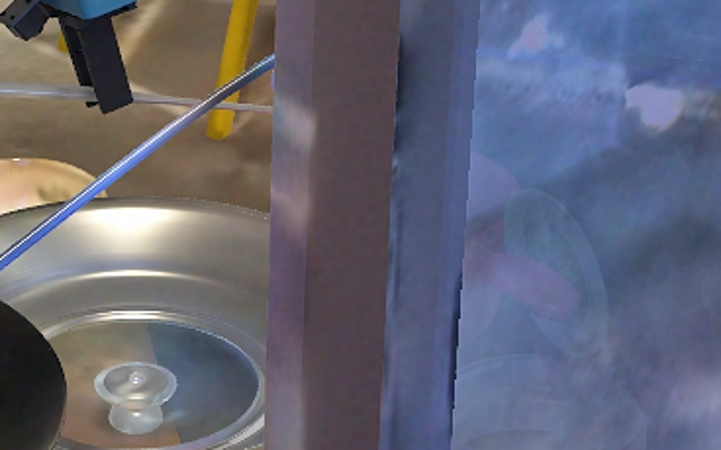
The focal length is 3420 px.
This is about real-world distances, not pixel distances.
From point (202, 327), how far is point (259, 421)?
12.3cm

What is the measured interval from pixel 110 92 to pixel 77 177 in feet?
0.204

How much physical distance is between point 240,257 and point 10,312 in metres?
0.319

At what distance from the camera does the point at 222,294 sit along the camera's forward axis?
7.369 feet

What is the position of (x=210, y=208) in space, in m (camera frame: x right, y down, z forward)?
(-0.100, -0.011, 2.273)

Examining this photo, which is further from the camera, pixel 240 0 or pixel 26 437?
pixel 240 0

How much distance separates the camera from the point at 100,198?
2.284 meters

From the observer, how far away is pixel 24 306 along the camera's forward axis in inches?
87.65

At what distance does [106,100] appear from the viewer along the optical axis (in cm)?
234.4

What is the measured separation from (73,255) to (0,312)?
11.49 inches

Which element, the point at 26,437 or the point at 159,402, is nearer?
the point at 26,437

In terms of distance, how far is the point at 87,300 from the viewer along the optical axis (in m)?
2.241

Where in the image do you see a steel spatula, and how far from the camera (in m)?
(18, 89), 2.319 m

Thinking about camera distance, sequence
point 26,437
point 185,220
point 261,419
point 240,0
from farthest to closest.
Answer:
point 240,0 → point 185,220 → point 261,419 → point 26,437

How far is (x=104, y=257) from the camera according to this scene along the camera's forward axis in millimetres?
2260

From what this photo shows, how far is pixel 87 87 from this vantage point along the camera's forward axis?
2352 mm

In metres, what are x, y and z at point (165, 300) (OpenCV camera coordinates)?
(-0.128, 0.049, 2.245)

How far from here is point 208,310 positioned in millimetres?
2237
